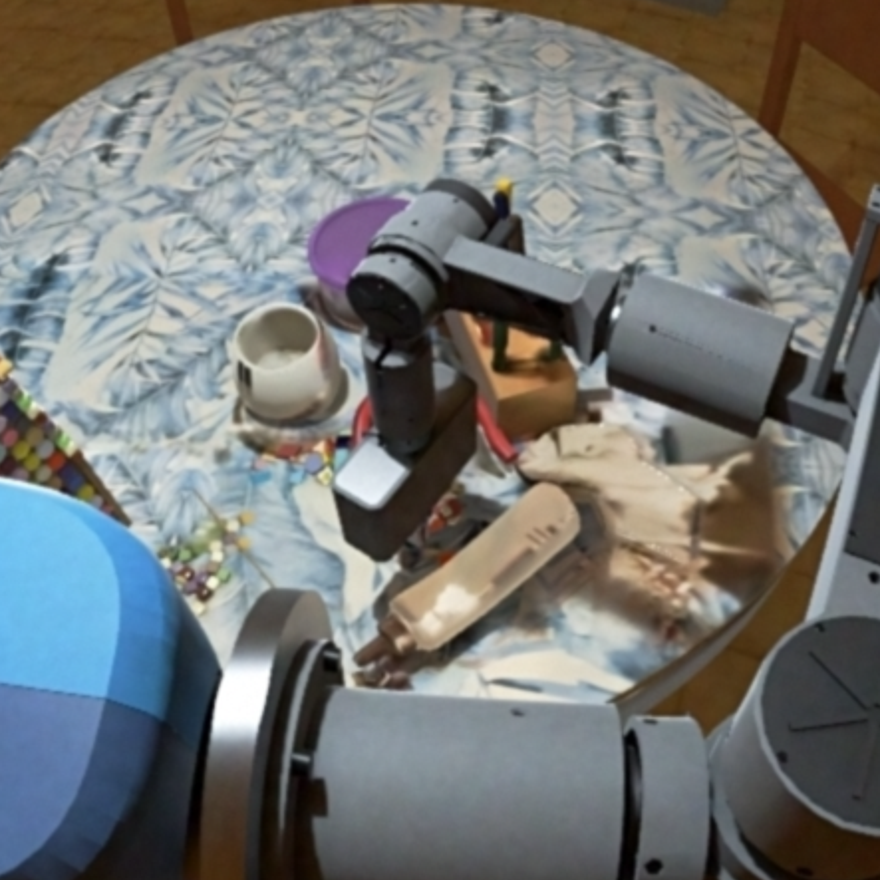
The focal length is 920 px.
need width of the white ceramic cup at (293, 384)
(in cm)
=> 10.4
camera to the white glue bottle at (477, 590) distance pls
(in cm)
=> 75.5
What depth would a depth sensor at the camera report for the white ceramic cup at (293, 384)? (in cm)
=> 85.8
